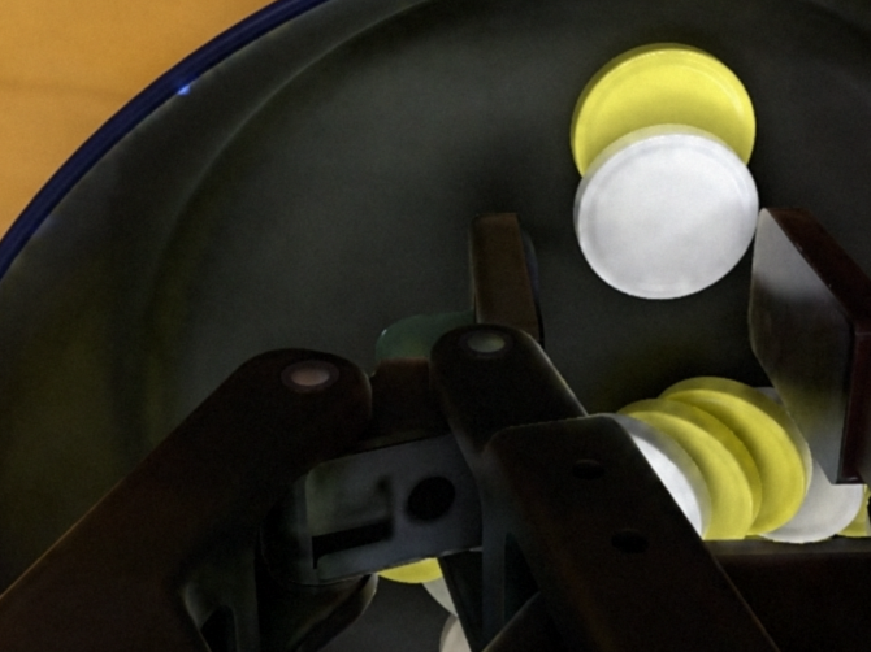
- What's the z-distance of the white disc @ <685, 190> from the camera? [inches]
- The white disc @ <685, 190> sits 6.8 inches from the camera.
- narrower than 2 inches, the white disc @ <685, 190>?
- yes
